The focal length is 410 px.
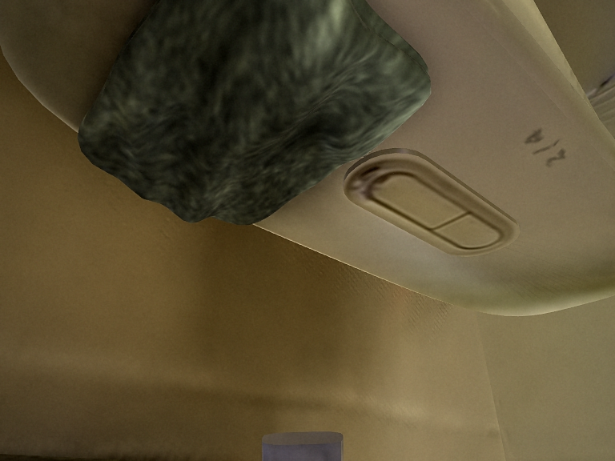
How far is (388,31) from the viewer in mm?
127

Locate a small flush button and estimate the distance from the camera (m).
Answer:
(463,226), 0.226 m

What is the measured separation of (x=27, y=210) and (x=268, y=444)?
9.98 inches

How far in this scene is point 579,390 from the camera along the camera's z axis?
19.66 inches

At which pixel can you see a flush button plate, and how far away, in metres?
(429, 174), 0.189 metres

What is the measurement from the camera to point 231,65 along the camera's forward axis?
128mm

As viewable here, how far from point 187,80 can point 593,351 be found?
570 millimetres

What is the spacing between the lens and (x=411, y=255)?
0.859 ft

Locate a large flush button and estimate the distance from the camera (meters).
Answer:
(402,196), 0.204 meters

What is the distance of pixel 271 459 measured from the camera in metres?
0.105

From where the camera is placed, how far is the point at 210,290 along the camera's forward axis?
0.340 m

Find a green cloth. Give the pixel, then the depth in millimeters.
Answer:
[236, 67], 128 millimeters

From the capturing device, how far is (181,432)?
0.282 m

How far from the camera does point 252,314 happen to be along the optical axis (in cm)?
35.9

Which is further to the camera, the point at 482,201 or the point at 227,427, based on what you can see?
the point at 227,427

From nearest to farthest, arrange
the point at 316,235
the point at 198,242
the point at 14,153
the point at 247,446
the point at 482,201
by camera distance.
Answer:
the point at 482,201, the point at 316,235, the point at 14,153, the point at 247,446, the point at 198,242

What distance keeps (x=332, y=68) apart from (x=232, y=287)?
269 mm

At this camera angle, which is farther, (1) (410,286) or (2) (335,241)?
(1) (410,286)

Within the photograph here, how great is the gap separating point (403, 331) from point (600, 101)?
459 mm

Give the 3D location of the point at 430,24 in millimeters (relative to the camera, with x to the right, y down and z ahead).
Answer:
(40, -67, 134)

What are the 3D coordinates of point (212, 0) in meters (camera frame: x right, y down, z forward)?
(-0.026, -0.062, 0.112)
